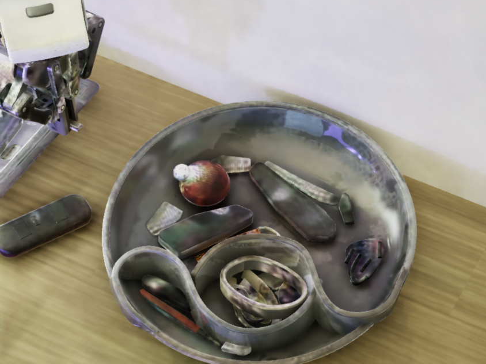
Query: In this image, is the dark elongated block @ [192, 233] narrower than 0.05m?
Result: yes
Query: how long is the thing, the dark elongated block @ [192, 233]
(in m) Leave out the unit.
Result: 0.08
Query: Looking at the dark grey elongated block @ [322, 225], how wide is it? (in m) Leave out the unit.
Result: 0.03
